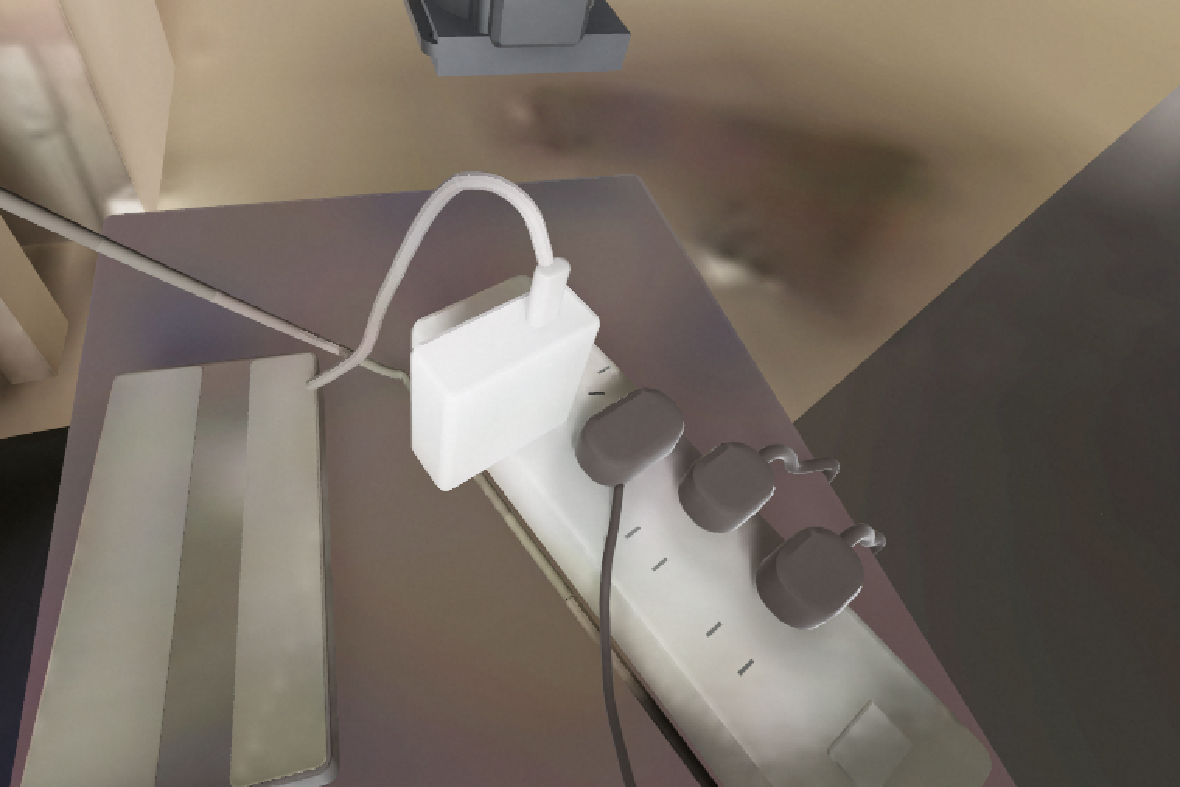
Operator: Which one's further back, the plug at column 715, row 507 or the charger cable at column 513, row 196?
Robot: The plug, it's more distant.
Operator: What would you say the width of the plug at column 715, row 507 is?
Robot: Just about 3.1 cm.
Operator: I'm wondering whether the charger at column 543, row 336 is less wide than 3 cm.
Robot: no
